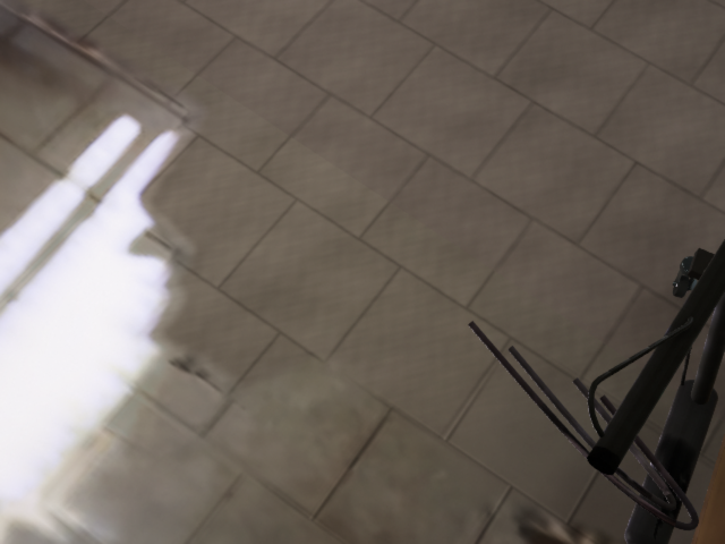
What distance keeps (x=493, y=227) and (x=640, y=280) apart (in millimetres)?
372

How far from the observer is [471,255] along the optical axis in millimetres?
2282

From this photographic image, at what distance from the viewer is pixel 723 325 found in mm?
1179

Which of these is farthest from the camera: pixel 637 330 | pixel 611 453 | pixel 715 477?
pixel 637 330

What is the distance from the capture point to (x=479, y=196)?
7.722 ft

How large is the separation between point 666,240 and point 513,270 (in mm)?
395

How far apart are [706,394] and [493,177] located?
1125 millimetres

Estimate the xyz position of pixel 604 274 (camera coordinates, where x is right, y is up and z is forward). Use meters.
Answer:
(0.578, -0.007, 2.281)

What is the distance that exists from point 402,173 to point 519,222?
31.1 centimetres

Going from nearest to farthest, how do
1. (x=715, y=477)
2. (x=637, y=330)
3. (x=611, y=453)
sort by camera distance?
(x=611, y=453), (x=715, y=477), (x=637, y=330)

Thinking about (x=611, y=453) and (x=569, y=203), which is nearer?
(x=611, y=453)

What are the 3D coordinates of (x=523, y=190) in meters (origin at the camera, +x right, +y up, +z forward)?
(0.401, 0.201, 2.369)

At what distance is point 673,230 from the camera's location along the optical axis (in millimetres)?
2346

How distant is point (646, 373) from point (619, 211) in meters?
1.51

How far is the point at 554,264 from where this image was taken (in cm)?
228.5

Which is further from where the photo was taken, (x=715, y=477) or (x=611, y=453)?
(x=715, y=477)

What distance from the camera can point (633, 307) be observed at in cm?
224.9

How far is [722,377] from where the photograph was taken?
218.5 centimetres

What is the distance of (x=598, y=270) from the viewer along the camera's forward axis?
228.6cm

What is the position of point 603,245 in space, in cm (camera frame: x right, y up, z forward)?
(58.4, 6.5, 231.6)

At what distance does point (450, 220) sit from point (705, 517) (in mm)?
1136

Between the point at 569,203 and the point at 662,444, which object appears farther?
the point at 569,203

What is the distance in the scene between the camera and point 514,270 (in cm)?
227.2
